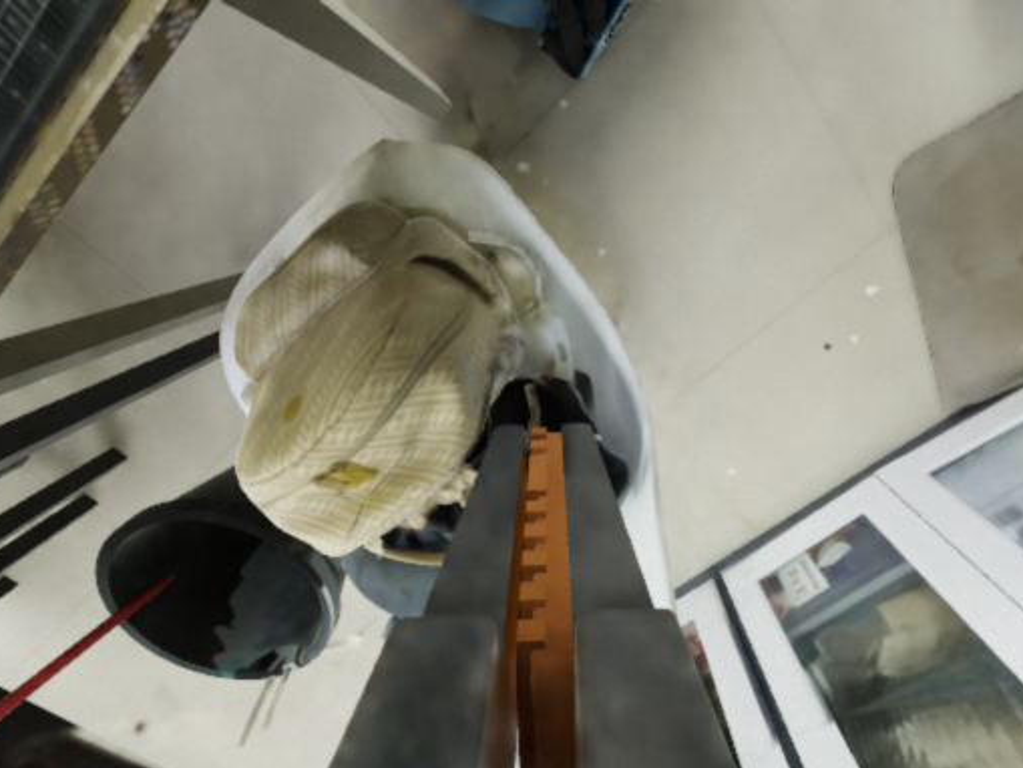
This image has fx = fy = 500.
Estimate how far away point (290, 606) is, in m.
1.114
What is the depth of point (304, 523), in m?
0.444
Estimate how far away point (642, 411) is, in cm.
56.9
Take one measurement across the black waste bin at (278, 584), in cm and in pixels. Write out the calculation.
Physical size ≈ 40.2 cm
Edges: (146, 507), (304, 665)
Apparent size = √((304 - 146)² + (665 - 507)²) = 223 px
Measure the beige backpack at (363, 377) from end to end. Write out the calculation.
Physical size ≈ 32.8 cm
Edges: (300, 538), (427, 217)
Apparent size = √((427 - 300)² + (538 - 217)²) = 345 px
